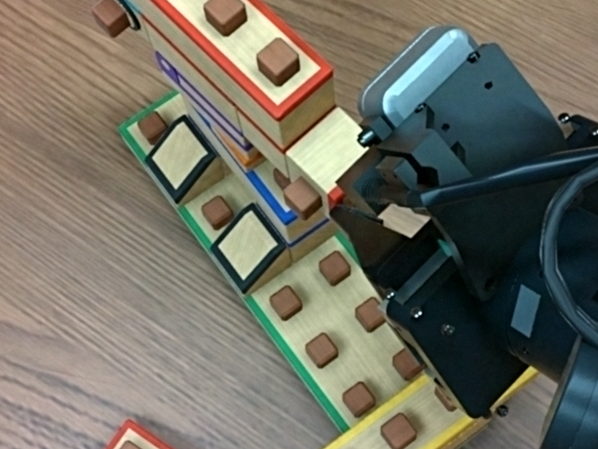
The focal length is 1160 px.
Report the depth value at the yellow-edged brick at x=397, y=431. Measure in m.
0.532 meters
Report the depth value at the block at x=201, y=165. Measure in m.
0.617 meters
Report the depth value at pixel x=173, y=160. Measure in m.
0.627 meters
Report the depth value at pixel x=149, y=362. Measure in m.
0.629 meters
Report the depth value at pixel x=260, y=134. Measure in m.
0.503 meters
